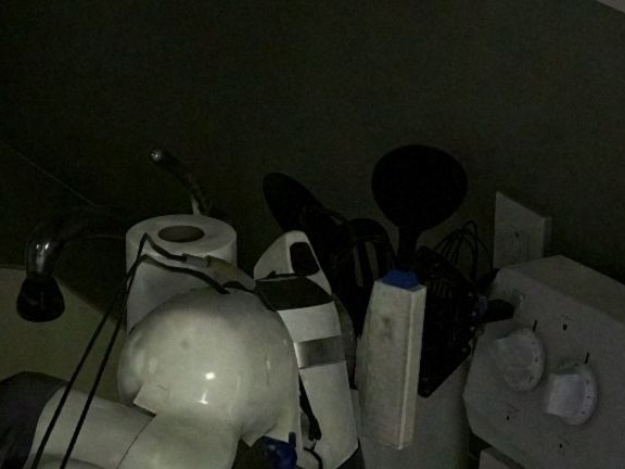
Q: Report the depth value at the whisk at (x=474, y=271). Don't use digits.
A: Two hundred sixty-four centimetres.
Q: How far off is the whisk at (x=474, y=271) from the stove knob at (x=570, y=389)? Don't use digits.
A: Twenty centimetres.
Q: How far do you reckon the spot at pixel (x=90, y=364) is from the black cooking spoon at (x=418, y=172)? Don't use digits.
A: Sixty-two centimetres.
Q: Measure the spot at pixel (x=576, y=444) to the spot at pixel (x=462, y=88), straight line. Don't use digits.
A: Forty centimetres.
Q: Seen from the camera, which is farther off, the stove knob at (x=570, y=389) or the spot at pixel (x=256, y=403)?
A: The stove knob at (x=570, y=389).
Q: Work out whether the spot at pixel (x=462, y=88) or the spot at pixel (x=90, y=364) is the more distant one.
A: The spot at pixel (x=90, y=364).
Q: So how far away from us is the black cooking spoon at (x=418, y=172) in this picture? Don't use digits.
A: Two hundred seventy-one centimetres.
